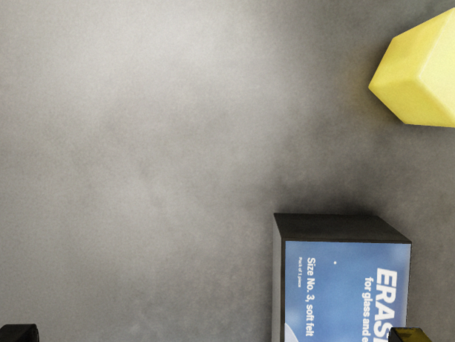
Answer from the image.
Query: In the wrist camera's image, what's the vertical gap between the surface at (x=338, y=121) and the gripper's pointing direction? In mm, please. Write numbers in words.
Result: Fifty-five millimetres up
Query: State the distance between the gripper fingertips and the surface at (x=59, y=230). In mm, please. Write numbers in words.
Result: One hundred eight millimetres
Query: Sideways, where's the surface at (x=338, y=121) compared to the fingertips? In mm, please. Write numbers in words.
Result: Fifty-five millimetres right
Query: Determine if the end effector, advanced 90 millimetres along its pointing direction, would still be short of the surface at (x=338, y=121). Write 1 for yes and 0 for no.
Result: 0
